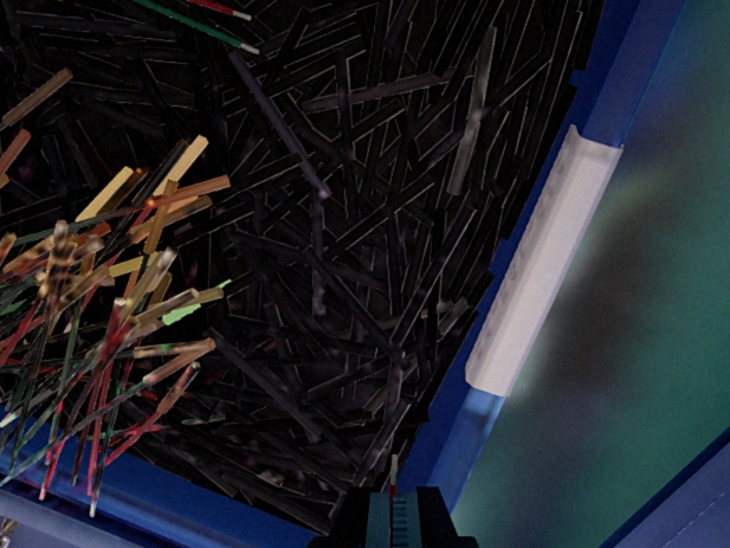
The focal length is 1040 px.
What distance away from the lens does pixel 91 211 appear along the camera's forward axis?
7.51 inches

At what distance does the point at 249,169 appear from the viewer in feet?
0.617

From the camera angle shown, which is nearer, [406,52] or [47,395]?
[406,52]

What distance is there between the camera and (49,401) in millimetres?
218

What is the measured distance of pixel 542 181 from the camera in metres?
0.189

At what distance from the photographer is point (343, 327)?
197 millimetres

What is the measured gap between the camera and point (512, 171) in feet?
0.596

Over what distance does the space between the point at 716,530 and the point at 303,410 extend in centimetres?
9.1

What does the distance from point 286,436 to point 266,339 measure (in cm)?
2.0

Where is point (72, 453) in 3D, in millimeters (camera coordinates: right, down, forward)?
(-61, 38, 219)

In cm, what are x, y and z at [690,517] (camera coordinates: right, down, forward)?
(6.1, 4.5, 19.2)

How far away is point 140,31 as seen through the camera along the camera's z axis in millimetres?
185

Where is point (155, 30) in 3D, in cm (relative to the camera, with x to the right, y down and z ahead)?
(-3.7, -4.3, 18.4)

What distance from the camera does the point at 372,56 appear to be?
0.583 feet

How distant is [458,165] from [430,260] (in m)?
0.019

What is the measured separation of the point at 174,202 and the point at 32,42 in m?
0.042

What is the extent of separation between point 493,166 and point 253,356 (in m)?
0.059

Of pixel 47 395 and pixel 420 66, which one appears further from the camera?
pixel 47 395

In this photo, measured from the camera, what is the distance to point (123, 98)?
0.189 meters

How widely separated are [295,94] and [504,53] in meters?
0.038
